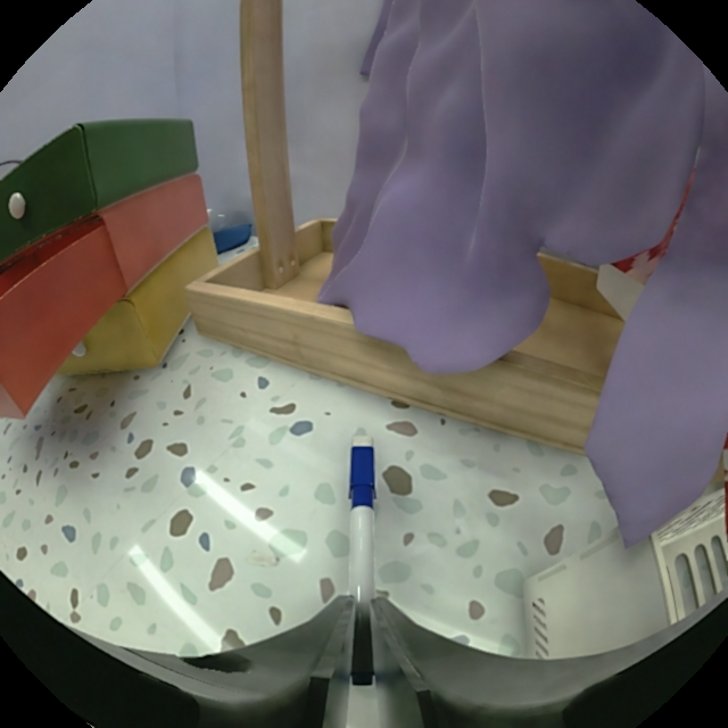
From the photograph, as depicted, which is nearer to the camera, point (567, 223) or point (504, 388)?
point (567, 223)

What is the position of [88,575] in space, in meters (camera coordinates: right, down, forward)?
(-0.165, 0.126, 0.103)

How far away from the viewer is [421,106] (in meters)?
0.15

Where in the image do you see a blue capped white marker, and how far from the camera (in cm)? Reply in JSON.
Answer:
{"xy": [357, 586], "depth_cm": 8.9}

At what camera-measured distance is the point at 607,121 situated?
2.37 inches

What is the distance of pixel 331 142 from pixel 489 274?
0.40 metres

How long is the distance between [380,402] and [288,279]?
0.20m

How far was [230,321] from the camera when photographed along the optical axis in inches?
9.60

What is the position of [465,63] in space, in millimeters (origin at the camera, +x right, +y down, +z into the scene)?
(56, -167, 109)

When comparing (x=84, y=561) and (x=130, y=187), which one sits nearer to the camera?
(x=84, y=561)

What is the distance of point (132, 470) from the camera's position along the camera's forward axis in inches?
6.50

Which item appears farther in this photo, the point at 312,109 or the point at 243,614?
the point at 312,109

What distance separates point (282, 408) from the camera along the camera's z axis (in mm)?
211

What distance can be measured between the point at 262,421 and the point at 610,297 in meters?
0.33

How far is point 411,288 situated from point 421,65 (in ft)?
0.50

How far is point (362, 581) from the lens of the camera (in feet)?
0.29

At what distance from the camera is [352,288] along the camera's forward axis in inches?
7.70

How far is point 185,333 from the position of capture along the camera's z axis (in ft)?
0.95
